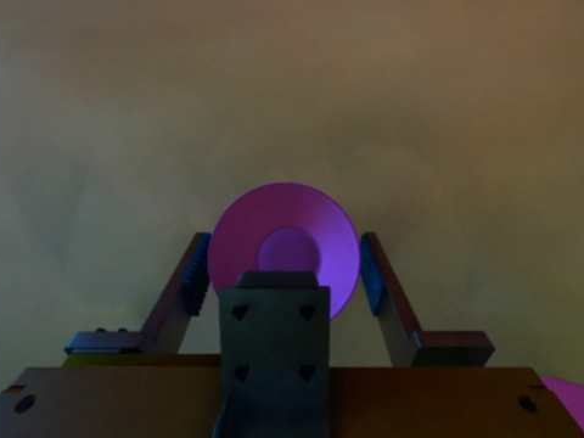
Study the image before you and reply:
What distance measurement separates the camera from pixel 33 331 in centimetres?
21.0

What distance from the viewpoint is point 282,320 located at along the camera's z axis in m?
0.066

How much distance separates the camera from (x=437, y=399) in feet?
0.245

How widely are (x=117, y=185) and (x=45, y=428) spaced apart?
0.647 ft

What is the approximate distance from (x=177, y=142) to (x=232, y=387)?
214 mm

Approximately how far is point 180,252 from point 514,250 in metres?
0.267

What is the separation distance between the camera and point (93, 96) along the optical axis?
24.2 centimetres

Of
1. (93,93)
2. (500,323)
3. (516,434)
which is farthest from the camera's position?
(93,93)

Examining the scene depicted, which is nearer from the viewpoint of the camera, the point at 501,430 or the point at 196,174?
the point at 501,430

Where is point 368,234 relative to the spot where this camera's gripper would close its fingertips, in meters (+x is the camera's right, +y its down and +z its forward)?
(0.048, -0.009, -0.008)

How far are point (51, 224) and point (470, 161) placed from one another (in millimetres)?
353

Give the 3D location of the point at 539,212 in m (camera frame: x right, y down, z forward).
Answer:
(0.202, -0.006, 0.219)

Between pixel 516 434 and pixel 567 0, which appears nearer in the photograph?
pixel 516 434

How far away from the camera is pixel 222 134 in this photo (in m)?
0.234

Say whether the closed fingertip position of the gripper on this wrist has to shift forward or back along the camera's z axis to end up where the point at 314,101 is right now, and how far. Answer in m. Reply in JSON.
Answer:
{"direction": "forward", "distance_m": 0.073}

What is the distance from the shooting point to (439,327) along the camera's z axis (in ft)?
0.676

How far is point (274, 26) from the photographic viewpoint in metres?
0.251

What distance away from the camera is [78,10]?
0.841ft

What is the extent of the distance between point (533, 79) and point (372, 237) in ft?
0.759

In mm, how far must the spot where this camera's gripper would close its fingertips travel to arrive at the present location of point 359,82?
172

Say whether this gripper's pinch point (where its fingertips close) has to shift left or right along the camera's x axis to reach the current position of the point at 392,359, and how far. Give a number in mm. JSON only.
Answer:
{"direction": "right", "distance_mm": 47}

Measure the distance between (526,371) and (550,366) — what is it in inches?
7.22

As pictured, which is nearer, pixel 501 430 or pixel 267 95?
pixel 501 430

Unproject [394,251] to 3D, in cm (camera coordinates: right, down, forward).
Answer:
(8.3, 2.6, 21.6)

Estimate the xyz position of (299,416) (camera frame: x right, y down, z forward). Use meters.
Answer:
(0.002, 0.051, 0.069)

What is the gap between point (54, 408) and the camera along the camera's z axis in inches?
2.89

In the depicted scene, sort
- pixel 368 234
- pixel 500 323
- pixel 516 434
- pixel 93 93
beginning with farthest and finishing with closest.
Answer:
1. pixel 93 93
2. pixel 500 323
3. pixel 368 234
4. pixel 516 434
